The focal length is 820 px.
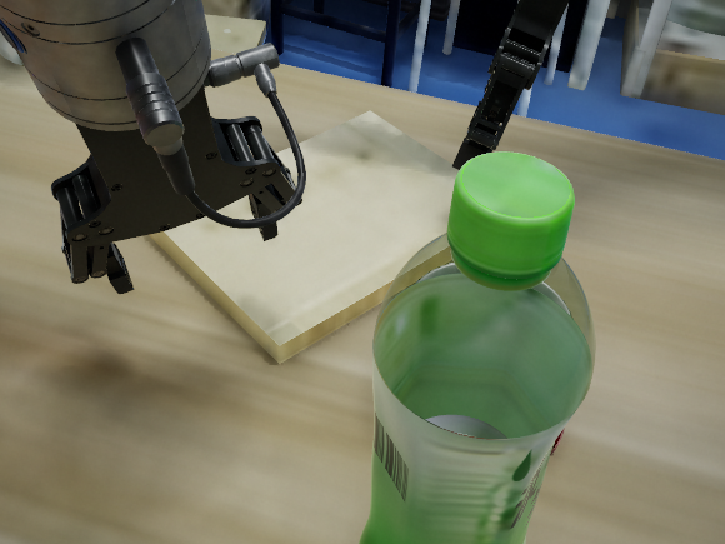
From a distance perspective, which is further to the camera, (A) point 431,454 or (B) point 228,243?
(B) point 228,243

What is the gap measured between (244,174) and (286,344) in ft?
0.39

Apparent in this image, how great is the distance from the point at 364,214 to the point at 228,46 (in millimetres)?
816

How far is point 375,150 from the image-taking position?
54.8 cm

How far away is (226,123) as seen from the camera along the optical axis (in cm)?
33.9

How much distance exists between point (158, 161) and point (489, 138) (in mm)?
210

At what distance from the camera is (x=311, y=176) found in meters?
0.52

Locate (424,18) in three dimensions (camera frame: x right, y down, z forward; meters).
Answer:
(0.137, -0.563, 1.824)

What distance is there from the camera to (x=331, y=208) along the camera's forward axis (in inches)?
19.81

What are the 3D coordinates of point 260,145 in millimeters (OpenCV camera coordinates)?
(-43, -53, 344)

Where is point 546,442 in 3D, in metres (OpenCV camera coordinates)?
(0.051, 0.047, 0.224)

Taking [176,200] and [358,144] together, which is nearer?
[176,200]

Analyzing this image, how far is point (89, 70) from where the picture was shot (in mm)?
226

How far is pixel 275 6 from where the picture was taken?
198.4cm

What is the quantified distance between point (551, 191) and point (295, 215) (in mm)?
310

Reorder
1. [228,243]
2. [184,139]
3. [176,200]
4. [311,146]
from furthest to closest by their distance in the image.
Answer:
[311,146], [228,243], [176,200], [184,139]

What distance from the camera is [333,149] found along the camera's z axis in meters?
0.55

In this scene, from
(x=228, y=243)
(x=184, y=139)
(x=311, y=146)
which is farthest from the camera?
(x=311, y=146)

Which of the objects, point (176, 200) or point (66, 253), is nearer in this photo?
point (176, 200)

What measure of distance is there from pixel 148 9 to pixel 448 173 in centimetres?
33.8

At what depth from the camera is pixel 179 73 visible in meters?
0.24

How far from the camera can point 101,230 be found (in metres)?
0.33

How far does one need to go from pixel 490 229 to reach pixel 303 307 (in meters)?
0.26
